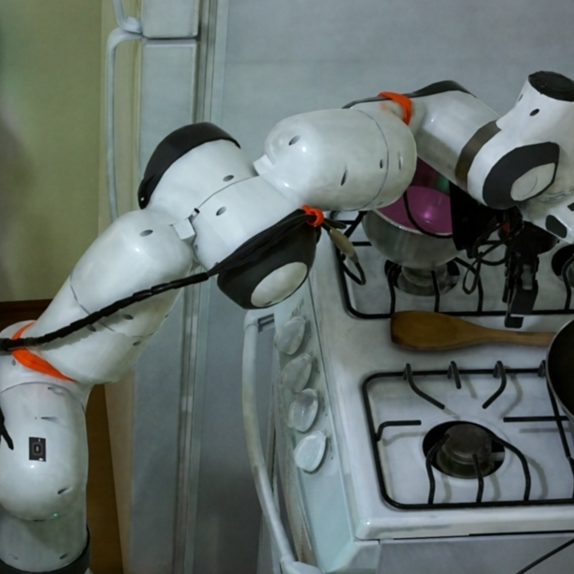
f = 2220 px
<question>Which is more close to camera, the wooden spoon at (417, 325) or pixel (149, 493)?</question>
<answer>The wooden spoon at (417, 325), by the look of it.</answer>
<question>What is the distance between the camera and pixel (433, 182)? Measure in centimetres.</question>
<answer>Pixel (433, 182) sits about 295 cm away.</answer>
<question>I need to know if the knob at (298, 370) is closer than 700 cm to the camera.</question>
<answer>Yes.</answer>
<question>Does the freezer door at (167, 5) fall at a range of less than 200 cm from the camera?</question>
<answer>No.</answer>
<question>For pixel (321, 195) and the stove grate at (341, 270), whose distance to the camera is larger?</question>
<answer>The stove grate at (341, 270) sits farther back.</answer>
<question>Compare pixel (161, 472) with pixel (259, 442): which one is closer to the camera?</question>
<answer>Pixel (259, 442), I think.</answer>
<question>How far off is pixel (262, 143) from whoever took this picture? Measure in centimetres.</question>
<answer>302 cm from the camera.</answer>
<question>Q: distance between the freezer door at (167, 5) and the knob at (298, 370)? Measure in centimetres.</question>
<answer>50 cm</answer>
